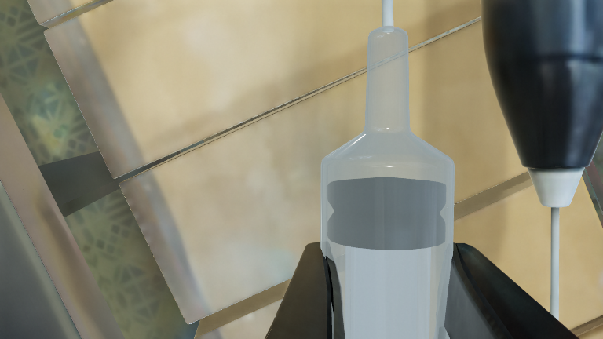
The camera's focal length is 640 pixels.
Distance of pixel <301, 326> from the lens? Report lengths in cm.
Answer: I'd say 6.9 cm.
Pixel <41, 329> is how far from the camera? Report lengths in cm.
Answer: 15.6 cm.
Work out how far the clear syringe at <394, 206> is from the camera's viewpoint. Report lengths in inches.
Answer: 3.2 in.
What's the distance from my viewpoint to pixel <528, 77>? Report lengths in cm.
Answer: The depth is 13.6 cm.
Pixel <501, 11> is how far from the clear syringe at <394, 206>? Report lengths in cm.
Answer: ~7.4 cm
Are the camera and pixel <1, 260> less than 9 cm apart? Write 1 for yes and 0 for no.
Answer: 0
